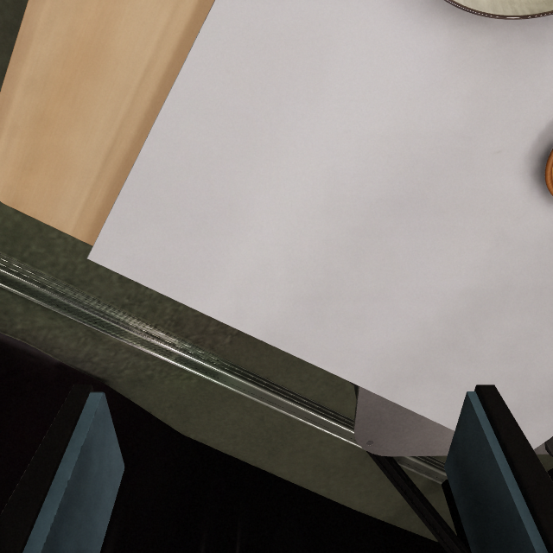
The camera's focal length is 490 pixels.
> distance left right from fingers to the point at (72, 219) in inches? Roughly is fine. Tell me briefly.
7 inches to the left, approximately.
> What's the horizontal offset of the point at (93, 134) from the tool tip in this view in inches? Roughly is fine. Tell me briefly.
5 inches to the left, approximately.
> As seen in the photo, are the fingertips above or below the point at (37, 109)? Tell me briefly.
The fingertips appear below the point at (37, 109) in the photo.
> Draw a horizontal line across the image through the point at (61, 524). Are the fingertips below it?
No.
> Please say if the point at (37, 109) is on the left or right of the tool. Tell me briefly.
Confirmed: left.
